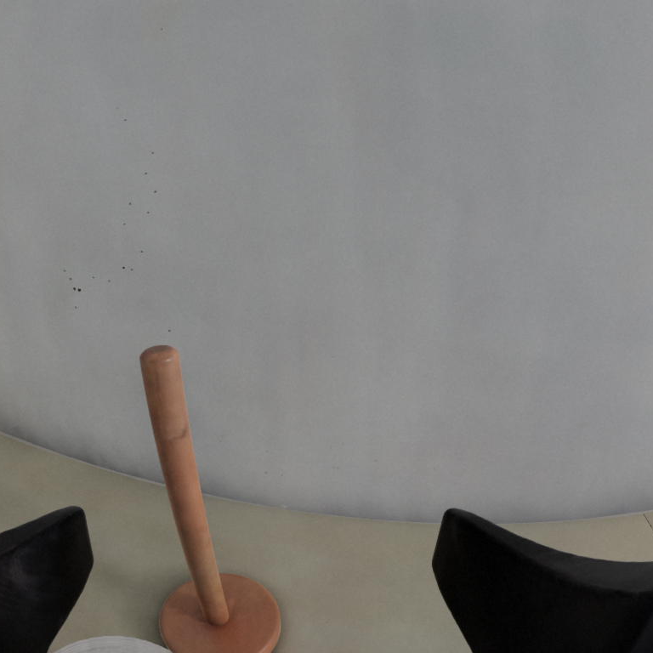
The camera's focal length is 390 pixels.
* **the brown wooden holder at (217, 616) above/below tool axis (wrist cam):** Down 0.237m.
* **alignment offset from the tool axis to point (320, 126):** Right 0.050m, up 0.256m.
* **the brown wooden holder at (217, 616) side relative to gripper (left/right):** Left.
* **gripper advance to level with the brown wooden holder at (217, 616):** 0.207m.
* **point (340, 186) distance (gripper tips):** 0.363m.
* **gripper line to point (270, 59), vertical (wrist cam):** Up 0.340m.
